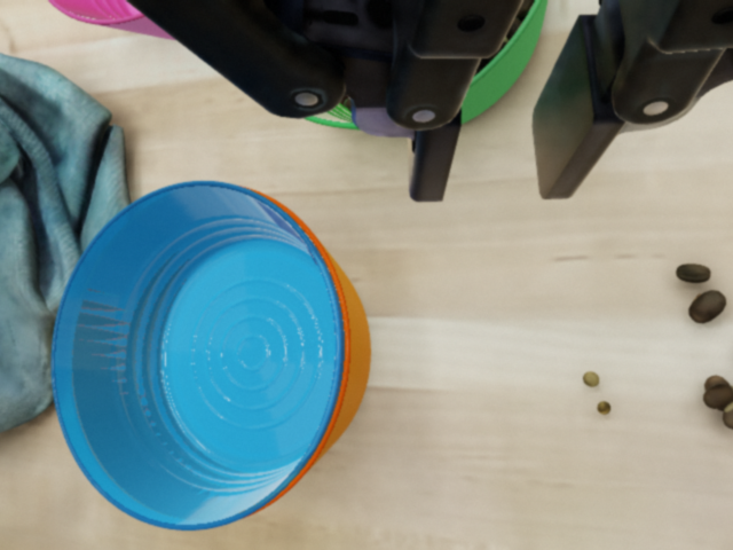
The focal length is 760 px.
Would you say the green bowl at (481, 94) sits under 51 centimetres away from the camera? Yep.
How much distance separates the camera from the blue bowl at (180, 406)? About 31.1 centimetres.
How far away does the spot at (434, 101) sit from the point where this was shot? About 11.9 centimetres.
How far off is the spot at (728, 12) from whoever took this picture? About 9.4 centimetres.
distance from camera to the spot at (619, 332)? About 26.0 centimetres.
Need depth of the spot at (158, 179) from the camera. About 34.3 centimetres.
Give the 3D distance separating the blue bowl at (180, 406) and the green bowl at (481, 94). About 17.2 centimetres.
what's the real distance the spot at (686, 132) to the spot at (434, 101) About 17.3 centimetres.
